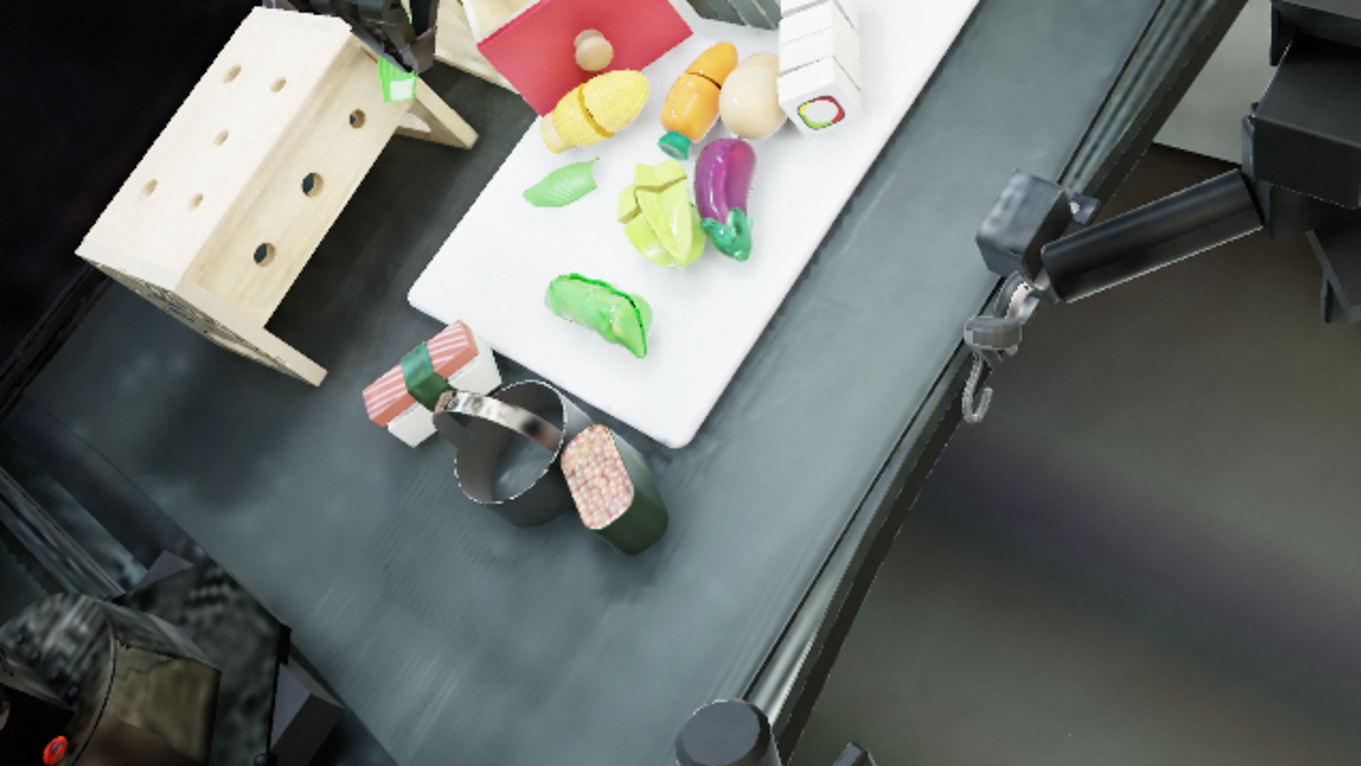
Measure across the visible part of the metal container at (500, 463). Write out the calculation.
Physical size ~ 7.8 cm
Edges: (489, 511), (521, 382)
Size in pixels = sqrt((521 - 489)**2 + (511 - 382)**2) = 133 px
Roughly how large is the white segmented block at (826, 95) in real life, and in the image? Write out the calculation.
Physical size ~ 4.2 cm
Edges: (785, 112), (852, 85)
Size in pixels = sqrt((852 - 785)**2 + (112 - 85)**2) = 72 px
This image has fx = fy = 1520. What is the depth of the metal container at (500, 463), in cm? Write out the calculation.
Depth = focal length * physical size / size in pixels = 1520 * 7.8 / 133 = 89.1 cm
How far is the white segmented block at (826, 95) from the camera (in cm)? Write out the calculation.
Depth = focal length * physical size / size in pixels = 1520 * 4.2 / 72 = 88.7 cm
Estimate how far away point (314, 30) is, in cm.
100.0
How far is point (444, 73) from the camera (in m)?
1.135
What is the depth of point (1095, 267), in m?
0.568
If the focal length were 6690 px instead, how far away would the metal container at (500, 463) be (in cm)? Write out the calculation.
Depth = focal length * physical size / size in pixels = 6690 * 7.8 / 133 = 392.3 cm
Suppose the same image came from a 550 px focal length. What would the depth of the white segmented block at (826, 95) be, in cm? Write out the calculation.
Depth = focal length * physical size / size in pixels = 550 * 4.2 / 72 = 32.1 cm
